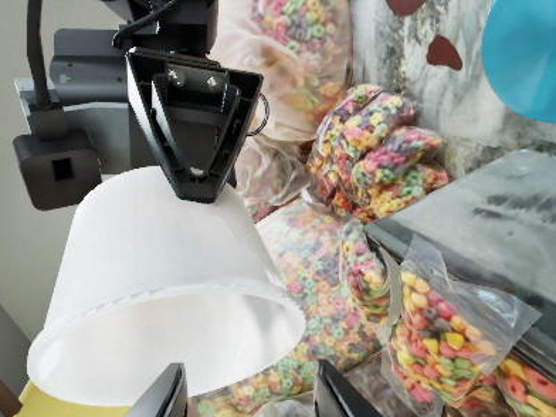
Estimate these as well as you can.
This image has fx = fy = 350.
Of the white plastic tub at (119, 311) and the point at (263, 53), the more distant from the viewpoint is the point at (263, 53).
The photo places the point at (196, 73) at a depth of 6.8 inches.
The distance from the camera to the sealed cereal bag at (363, 274) is 13.0 inches.
Between the point at (182, 409) and the point at (516, 386), the greater distance from the camera belongs to the point at (516, 386).
The camera depth at the point at (178, 146) is 5.8 inches.
The point at (122, 136) appears at a camera distance of 8.8 inches.
